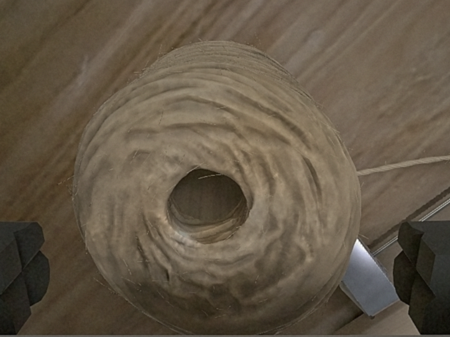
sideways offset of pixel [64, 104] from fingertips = 73 mm to the left
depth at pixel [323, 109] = 193 mm
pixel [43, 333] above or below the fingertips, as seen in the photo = below
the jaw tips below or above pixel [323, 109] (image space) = below
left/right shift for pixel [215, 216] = 2 mm to the left
